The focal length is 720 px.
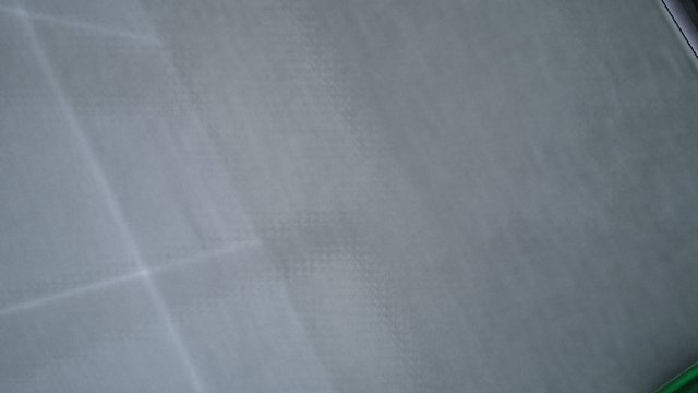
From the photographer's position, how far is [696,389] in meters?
0.172

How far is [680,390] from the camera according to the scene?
0.573 feet

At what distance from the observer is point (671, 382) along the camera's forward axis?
0.179m

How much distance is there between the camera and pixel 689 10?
600 millimetres

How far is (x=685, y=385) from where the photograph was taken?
0.571ft

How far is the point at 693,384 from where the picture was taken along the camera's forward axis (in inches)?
6.81

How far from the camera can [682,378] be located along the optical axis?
17.6 cm

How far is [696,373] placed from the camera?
17.4 cm
